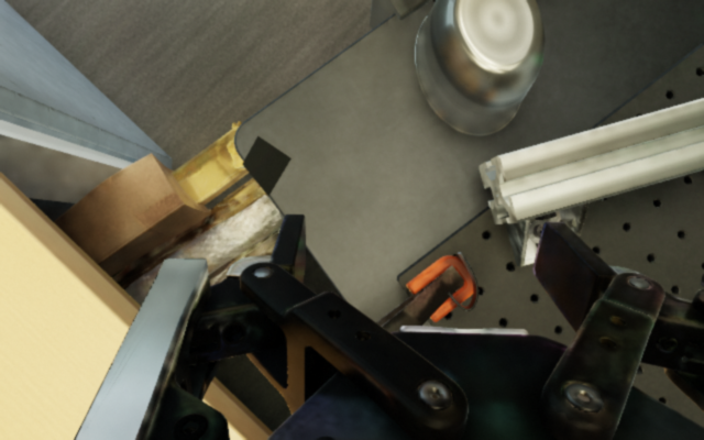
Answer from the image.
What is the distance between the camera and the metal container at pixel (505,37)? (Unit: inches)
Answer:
9.4 inches.
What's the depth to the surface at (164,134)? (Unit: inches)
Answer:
40.6 inches.
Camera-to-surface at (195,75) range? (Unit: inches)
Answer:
40.8 inches.
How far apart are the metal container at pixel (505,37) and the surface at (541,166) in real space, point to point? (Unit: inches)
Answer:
2.9 inches.
